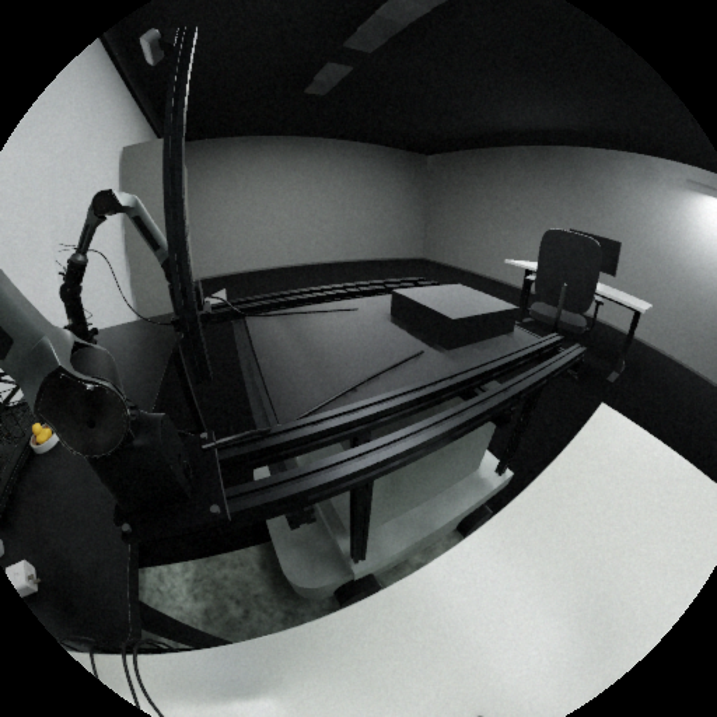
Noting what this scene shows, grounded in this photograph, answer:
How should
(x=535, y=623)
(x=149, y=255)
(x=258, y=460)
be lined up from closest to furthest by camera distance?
(x=535, y=623) < (x=258, y=460) < (x=149, y=255)

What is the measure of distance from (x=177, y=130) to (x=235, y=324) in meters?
0.501

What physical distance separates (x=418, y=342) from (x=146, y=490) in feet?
1.781

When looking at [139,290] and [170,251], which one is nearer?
[170,251]

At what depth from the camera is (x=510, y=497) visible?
99.0 centimetres

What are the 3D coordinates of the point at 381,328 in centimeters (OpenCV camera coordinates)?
(5.4, -7.0, 66.2)

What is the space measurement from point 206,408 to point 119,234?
5.573 ft

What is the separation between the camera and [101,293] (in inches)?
51.06

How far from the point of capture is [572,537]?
0.185m

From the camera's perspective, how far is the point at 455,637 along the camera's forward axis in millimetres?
127

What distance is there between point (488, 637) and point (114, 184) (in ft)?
9.319

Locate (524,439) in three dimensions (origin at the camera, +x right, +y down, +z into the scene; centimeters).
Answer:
(88.5, 43.0, 130.2)

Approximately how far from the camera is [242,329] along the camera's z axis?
0.660 metres

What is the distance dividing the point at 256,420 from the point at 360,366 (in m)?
0.209

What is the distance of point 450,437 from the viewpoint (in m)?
0.339

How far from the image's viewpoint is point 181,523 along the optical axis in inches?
7.31

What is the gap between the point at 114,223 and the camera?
1460mm

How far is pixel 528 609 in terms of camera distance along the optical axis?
13.5 cm

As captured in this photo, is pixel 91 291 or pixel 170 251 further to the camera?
pixel 91 291

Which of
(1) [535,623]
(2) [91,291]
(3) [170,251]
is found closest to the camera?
(1) [535,623]

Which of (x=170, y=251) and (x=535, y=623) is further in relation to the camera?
(x=170, y=251)

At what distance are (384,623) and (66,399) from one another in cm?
26.7

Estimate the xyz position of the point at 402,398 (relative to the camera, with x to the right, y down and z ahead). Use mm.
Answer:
(60, 54, 382)
